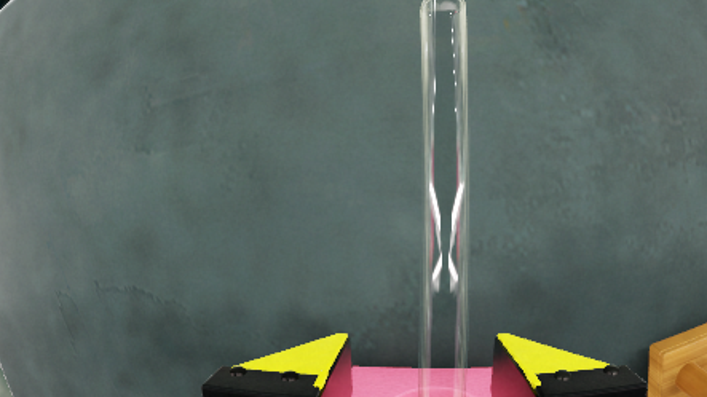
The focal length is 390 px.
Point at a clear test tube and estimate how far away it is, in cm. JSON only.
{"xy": [449, 212], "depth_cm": 13.7}
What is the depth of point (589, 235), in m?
0.167
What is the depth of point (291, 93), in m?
0.162
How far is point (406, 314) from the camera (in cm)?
17.4
